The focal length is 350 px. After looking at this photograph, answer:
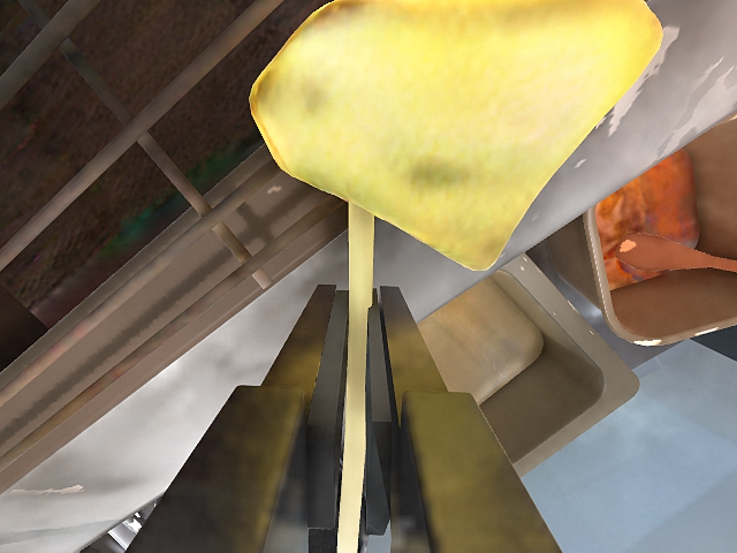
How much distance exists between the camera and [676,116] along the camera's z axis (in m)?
0.118

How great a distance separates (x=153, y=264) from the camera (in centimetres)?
7.3

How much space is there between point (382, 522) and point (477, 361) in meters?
0.297

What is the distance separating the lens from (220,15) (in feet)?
0.696

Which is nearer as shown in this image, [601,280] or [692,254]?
[601,280]

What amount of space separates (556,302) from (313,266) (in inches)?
7.51

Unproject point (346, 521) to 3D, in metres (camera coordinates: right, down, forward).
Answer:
(-0.005, 0.054, 0.077)

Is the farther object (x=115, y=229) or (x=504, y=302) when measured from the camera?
(x=504, y=302)

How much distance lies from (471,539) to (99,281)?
1.046ft

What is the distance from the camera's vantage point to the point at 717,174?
0.831ft

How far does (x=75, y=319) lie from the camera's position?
0.091 meters

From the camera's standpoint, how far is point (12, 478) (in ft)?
0.343

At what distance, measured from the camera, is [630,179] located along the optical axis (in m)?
0.133

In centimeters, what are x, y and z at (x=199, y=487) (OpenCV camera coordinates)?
(-1.1, 1.4, 2.2)

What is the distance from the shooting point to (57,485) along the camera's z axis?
0.417 feet

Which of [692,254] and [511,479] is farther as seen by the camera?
[692,254]
